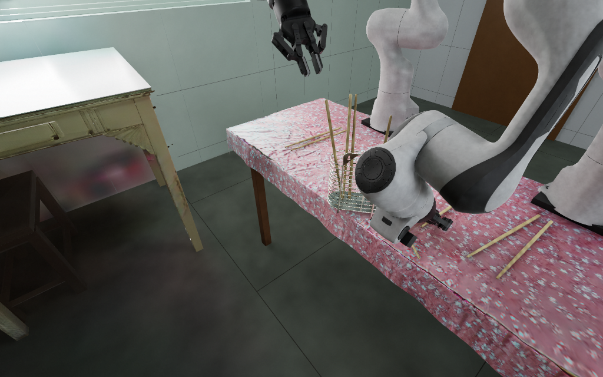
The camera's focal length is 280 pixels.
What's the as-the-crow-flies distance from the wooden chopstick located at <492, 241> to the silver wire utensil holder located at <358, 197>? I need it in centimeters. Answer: 31.8 cm
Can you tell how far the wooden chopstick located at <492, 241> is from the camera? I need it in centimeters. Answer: 62.5 cm
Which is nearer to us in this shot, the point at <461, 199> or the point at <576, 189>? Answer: The point at <461, 199>
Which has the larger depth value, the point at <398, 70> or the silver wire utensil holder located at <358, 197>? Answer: The point at <398, 70>
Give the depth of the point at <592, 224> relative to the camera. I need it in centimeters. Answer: 64.7 cm
